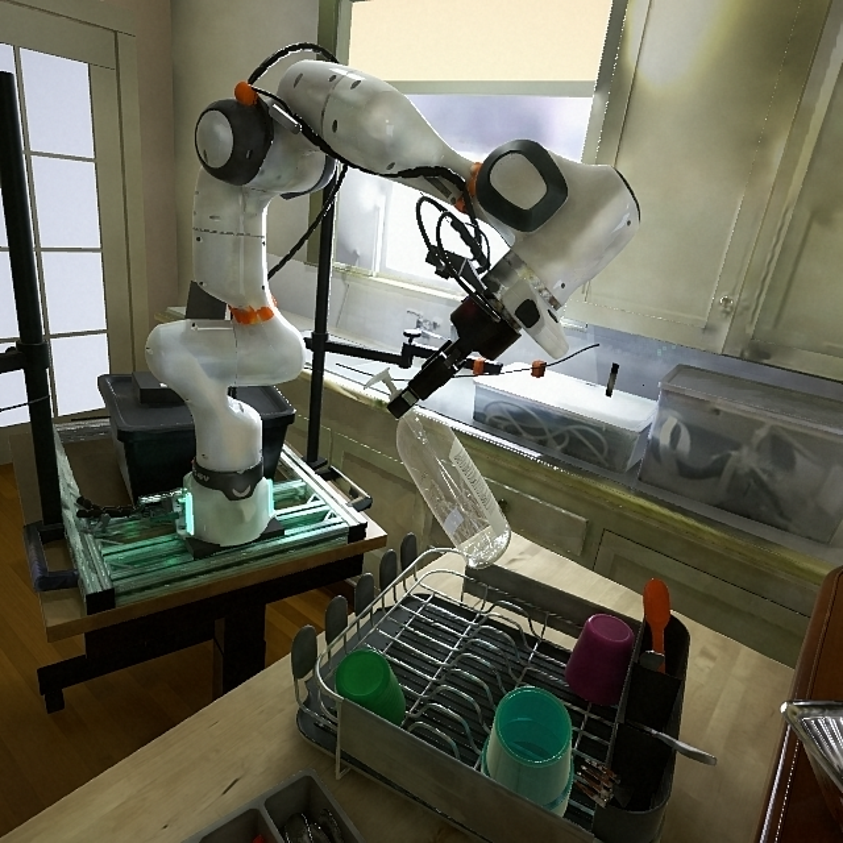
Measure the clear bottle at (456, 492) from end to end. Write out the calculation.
Physical size ≈ 20.9 cm
Opposite edges: (407, 411), (497, 560)
Size in pixels = √((497 - 407)² + (560 - 411)²) = 174 px
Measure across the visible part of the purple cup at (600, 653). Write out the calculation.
Physical size ≈ 10.2 cm
Opposite edges: (588, 700), (611, 616)
Size in pixels = √((611 - 588)² + (700 - 616)²) = 87 px
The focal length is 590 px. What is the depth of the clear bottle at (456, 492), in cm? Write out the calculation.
Depth = focal length × physical size / size in pixels = 590 × 20.9 / 174 = 70.9 cm
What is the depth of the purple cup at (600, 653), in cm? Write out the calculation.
Depth = focal length × physical size / size in pixels = 590 × 10.2 / 87 = 69.2 cm
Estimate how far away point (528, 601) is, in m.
0.82
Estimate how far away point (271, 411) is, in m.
1.31
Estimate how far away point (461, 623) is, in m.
0.84
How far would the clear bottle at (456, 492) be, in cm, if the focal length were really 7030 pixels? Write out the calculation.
Depth = focal length × physical size / size in pixels = 7030 × 20.9 / 174 = 844.4 cm
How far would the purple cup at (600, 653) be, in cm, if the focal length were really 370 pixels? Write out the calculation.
Depth = focal length × physical size / size in pixels = 370 × 10.2 / 87 = 43.4 cm
